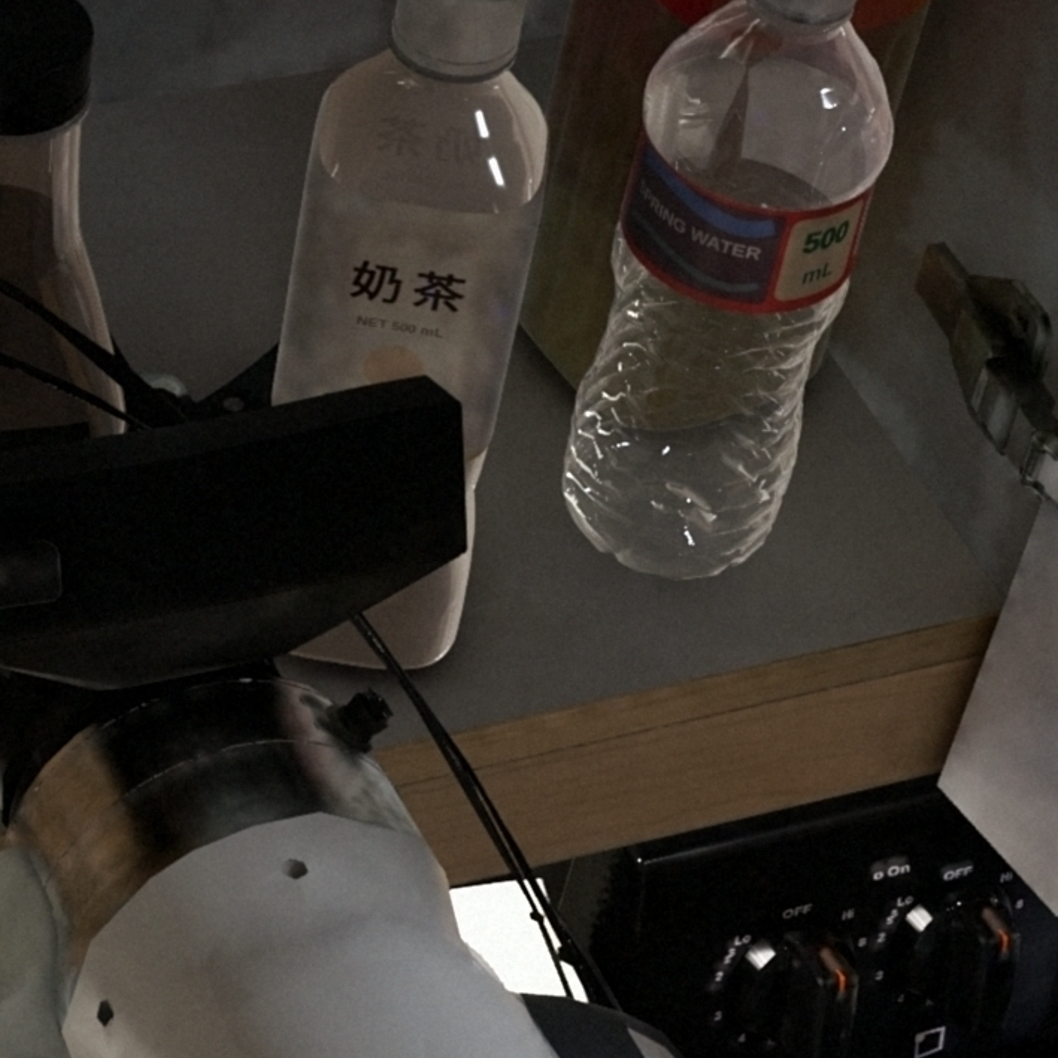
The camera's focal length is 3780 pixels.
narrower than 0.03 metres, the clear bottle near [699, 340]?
No.

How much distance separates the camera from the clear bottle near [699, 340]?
~0.999 metres.

